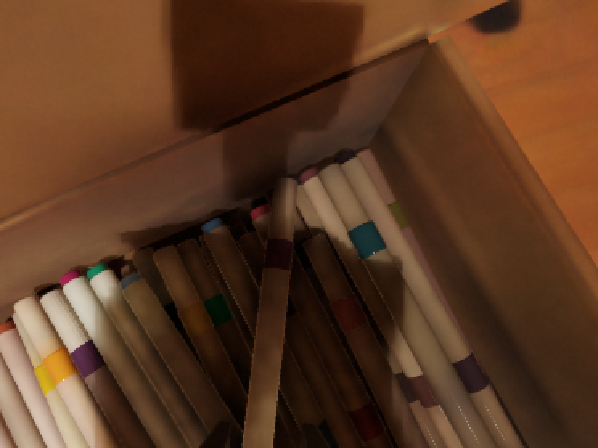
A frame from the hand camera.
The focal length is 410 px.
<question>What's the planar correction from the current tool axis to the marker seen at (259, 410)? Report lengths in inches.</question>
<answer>left by 0.1 inches; down by 0.8 inches</answer>
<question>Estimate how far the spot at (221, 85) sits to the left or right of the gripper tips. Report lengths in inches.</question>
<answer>left by 0.5 inches</answer>
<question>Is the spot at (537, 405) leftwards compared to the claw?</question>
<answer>no</answer>
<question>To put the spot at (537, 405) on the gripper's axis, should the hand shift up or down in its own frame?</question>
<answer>down</answer>
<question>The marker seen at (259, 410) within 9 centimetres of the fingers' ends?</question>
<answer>yes</answer>
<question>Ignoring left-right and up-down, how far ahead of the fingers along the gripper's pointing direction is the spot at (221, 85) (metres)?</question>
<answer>0.026 metres</answer>
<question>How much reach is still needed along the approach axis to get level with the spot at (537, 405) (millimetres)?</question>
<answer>44 millimetres</answer>
